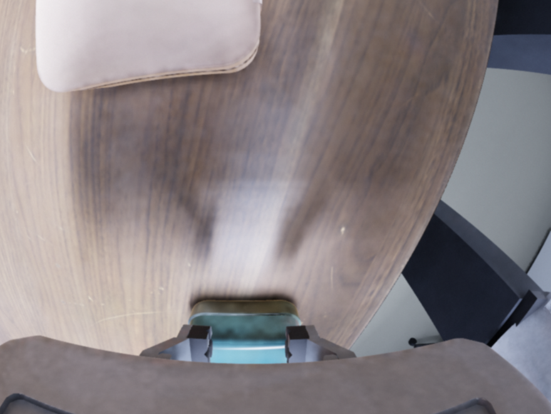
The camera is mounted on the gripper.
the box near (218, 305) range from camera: 7.3 inches
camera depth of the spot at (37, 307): 7.7 inches
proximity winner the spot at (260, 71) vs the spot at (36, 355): The spot at (36, 355)
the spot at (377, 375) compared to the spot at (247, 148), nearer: The spot at (377, 375)
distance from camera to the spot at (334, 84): 5.5 inches
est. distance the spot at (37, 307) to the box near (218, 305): 7.9 inches
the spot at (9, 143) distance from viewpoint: 5.1 inches
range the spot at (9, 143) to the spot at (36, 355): 6.3 inches
